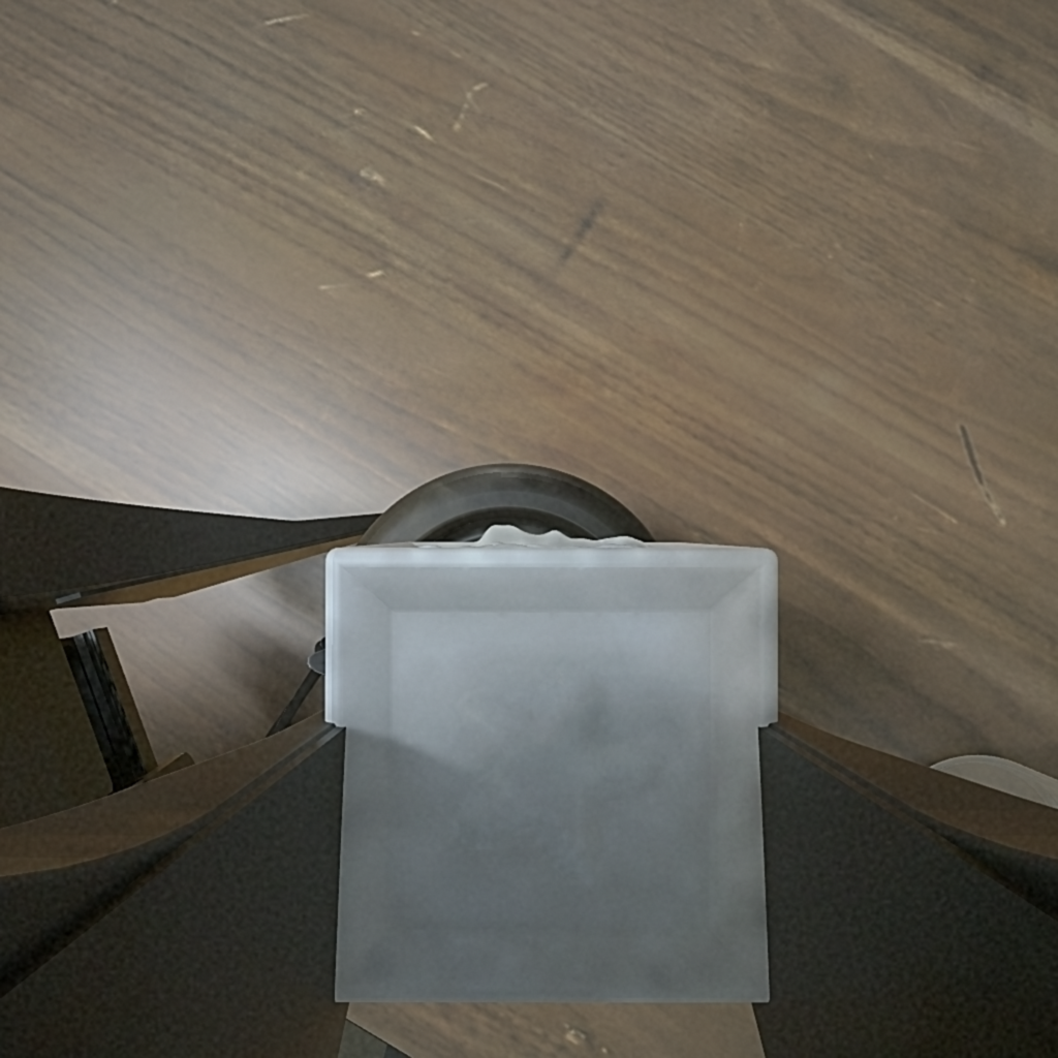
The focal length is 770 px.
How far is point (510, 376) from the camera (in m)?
0.270
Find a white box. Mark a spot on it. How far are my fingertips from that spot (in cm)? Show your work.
Where the fingertips would meet: at (542, 703), depth ≈ 12.0 cm
White box: at (624, 733), depth ≈ 9.0 cm
Forward = object depth − fingertip depth = 9.0 − 12.0 = -3.0 cm
Right of the fingertips ≈ 0.9 cm
Down from the fingertips ≈ -0.3 cm
Distance = √(forward² + right² + down²) = √((-3.0)² + 0.9² + (-0.3)²) = 3.1 cm
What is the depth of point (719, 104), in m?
0.275
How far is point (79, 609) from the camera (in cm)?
26.4
